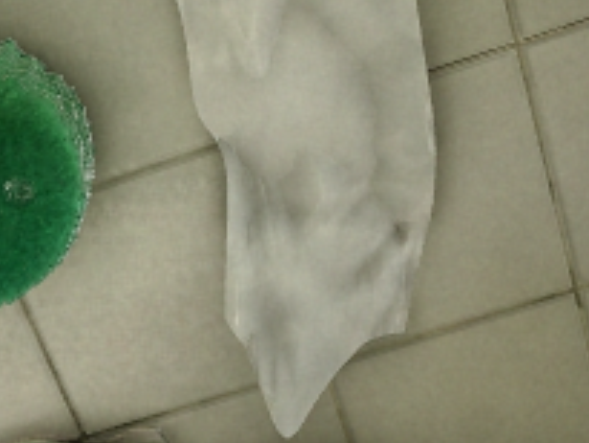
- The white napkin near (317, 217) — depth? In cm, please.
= 32.8
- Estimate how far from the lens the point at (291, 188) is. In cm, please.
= 32.9
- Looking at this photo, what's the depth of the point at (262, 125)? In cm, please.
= 31.7
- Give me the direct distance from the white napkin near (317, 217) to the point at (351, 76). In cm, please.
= 5.7
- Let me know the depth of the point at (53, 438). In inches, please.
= 14.4
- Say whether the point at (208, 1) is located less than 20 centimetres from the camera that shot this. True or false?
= false
